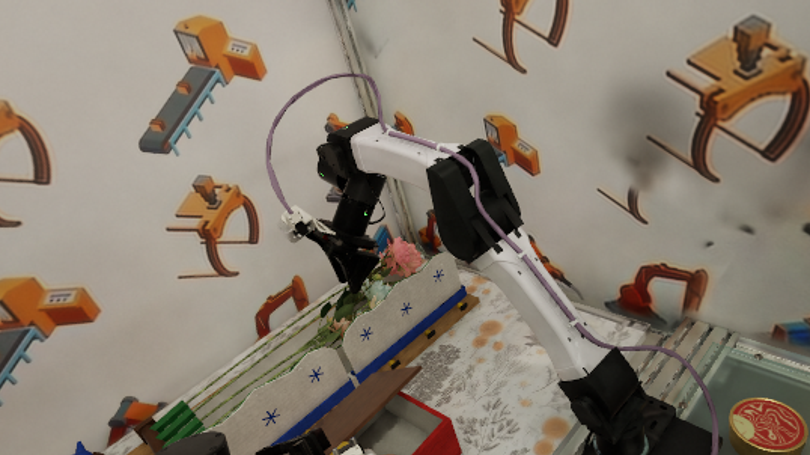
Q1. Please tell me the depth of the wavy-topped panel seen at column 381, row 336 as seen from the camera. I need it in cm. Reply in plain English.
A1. Approximately 93.9 cm.

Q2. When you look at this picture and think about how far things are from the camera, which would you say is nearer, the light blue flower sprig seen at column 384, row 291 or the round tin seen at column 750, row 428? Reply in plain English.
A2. Closer: the round tin

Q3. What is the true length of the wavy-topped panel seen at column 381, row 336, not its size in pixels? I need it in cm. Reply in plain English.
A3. 29.0 cm or so.

